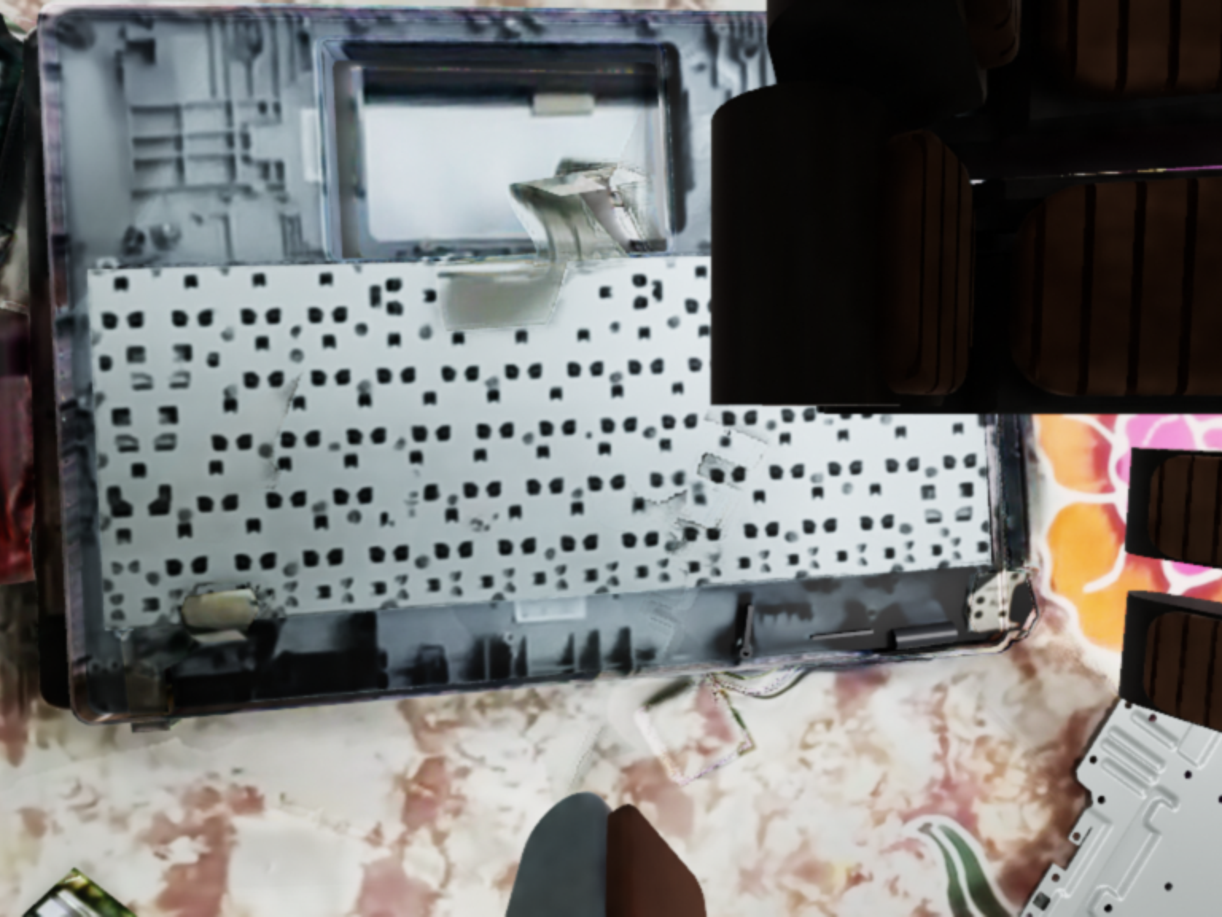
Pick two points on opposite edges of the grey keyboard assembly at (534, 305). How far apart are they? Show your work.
Physical size ≈ 22.5 cm
Opposite edges: (520, 8), (553, 686)
Size in pixels = √((553 − 520)² + (686 − 8)²) = 679 px
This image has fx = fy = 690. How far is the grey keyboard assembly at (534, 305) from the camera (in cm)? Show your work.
Depth = focal length × physical size ÷ size in pixels = 690 × 22.5 ÷ 679 = 22.9 cm
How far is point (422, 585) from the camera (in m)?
0.221
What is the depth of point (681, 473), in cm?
23.0
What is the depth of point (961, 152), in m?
0.064
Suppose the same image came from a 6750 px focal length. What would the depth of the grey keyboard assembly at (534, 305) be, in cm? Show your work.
Depth = focal length × physical size ÷ size in pixels = 6750 × 22.5 ÷ 679 = 223.7 cm
